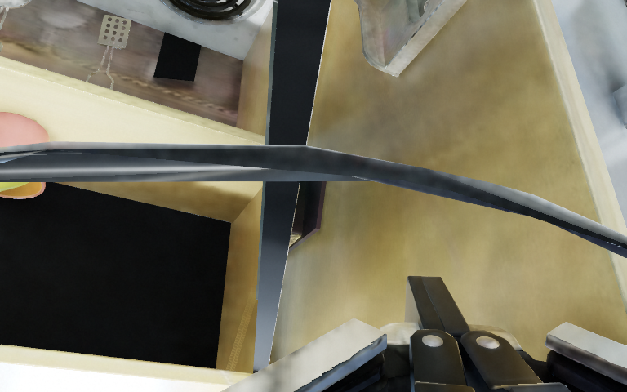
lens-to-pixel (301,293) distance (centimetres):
31.9
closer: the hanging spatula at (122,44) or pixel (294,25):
pixel (294,25)
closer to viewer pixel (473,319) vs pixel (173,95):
pixel (473,319)
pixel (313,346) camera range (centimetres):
10.8
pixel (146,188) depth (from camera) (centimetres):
45.2
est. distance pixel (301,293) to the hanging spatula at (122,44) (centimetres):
33.1
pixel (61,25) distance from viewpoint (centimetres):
55.3
